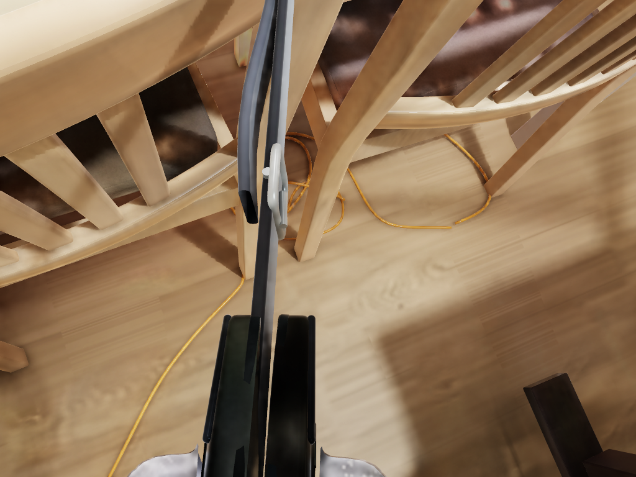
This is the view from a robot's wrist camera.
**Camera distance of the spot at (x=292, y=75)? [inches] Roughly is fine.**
13 inches

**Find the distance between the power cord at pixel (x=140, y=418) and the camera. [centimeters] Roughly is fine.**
95 centimeters

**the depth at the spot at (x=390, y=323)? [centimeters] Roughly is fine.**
107 centimeters

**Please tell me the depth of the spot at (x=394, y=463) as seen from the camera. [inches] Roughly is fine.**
39 inches

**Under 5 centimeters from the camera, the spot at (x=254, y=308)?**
no

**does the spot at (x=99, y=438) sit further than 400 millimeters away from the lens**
yes

